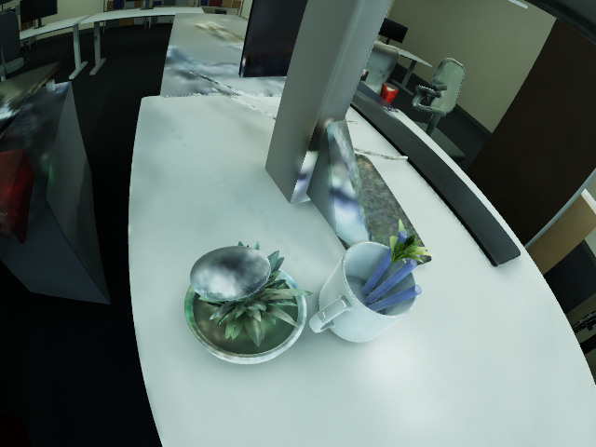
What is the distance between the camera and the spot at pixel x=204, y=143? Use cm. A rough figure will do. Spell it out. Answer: Forty-five centimetres.
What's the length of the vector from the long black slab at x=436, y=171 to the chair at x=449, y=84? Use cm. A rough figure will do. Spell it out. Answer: Eighty-four centimetres.
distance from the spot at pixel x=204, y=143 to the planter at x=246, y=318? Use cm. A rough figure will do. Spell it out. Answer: Thirty-five centimetres.
